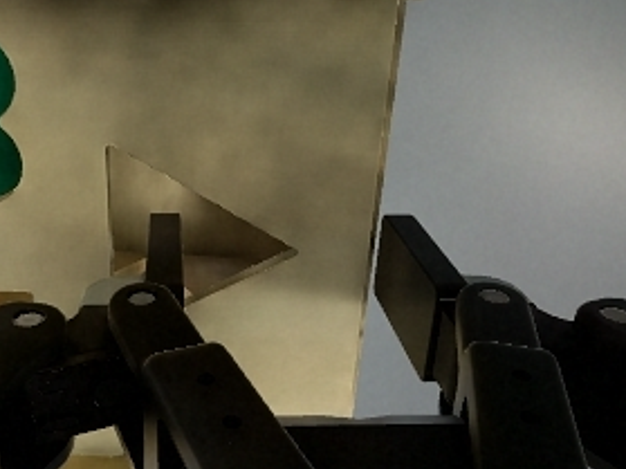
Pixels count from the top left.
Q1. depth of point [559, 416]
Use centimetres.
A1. 9.5 cm

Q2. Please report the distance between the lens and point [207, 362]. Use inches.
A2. 3.8 in

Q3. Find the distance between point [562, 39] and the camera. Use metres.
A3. 0.626 m

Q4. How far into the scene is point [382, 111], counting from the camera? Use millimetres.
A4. 152 mm

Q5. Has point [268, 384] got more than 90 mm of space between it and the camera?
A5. yes

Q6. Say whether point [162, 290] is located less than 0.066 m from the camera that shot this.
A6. no

